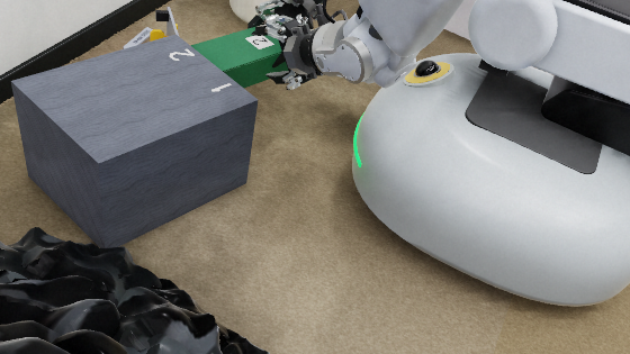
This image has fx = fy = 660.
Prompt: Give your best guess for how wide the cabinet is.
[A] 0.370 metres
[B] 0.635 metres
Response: A

